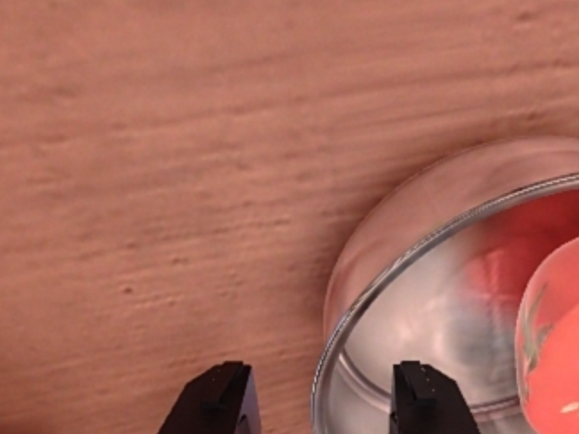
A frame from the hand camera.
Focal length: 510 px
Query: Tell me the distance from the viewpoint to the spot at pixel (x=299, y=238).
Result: Close to 4.5 inches.
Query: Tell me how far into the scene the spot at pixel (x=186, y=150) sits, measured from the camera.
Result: 4.1 inches from the camera.
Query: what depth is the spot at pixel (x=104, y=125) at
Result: 3.9 inches.
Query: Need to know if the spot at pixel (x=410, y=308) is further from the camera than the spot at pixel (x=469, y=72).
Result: Yep
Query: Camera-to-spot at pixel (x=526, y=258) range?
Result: Roughly 4.7 inches from the viewpoint.
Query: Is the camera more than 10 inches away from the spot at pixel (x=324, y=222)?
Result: Nope
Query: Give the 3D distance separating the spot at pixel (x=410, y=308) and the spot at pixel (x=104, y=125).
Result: My estimate is 3.1 inches.
